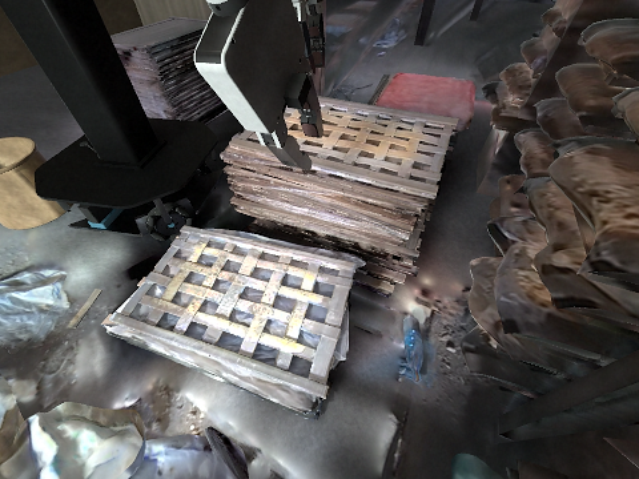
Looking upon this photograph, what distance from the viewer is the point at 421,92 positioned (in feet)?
3.951

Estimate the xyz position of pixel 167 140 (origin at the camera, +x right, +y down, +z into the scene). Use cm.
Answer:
(-56.6, -36.6, 101.5)

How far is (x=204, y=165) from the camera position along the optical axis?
3.649ft

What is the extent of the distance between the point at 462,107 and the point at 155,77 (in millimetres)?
1359

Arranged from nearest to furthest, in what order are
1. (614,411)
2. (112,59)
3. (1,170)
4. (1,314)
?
(614,411) < (112,59) < (1,314) < (1,170)

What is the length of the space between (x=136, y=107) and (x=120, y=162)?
186 millimetres

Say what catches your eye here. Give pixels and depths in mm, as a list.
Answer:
- woven lattice trays [329,144]: 723 mm

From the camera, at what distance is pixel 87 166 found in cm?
89.9

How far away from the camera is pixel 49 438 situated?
561 millimetres

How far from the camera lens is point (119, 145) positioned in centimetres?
85.0

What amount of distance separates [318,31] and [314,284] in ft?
2.302

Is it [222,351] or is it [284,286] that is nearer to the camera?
[222,351]

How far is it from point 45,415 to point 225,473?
432 mm

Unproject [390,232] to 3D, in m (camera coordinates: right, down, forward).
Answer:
(0.182, -0.017, 0.716)

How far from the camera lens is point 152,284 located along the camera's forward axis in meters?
0.727

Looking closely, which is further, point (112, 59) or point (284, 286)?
point (112, 59)

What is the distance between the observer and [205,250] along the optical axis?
2.582ft

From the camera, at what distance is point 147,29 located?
1.422 meters
